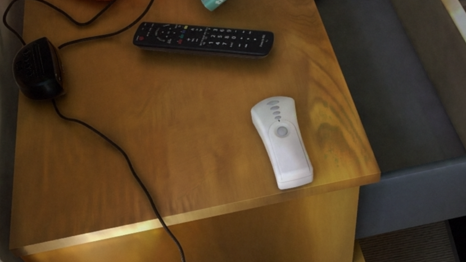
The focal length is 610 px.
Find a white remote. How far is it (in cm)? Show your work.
Position in the image: (283, 159)
Edges: (265, 147), (301, 137)
Apparent span = sqrt((301 - 265)**2 + (147 - 137)**2) = 37 px
True span ~ 4.9 cm
Distance from the camera = focal length * true span / apparent span = 610 * 4.9 / 37 = 80.8 cm
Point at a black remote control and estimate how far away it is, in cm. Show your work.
Position in the image: (153, 31)
Edges: (134, 35), (273, 45)
Apparent span = sqrt((273 - 134)**2 + (45 - 35)**2) = 139 px
True span ~ 21.4 cm
Distance from the camera = focal length * true span / apparent span = 610 * 21.4 / 139 = 93.9 cm
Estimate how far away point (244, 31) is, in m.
0.911
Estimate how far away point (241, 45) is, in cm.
89.1
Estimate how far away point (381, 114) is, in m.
1.108
